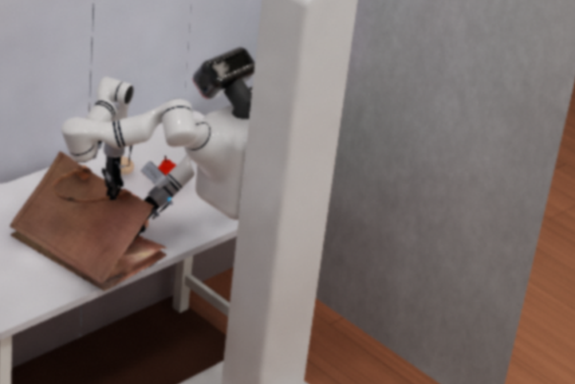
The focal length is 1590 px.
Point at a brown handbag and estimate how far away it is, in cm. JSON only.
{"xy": [94, 243], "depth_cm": 435.2}
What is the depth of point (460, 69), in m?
4.83
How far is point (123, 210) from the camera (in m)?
4.36
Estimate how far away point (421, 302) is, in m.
5.26
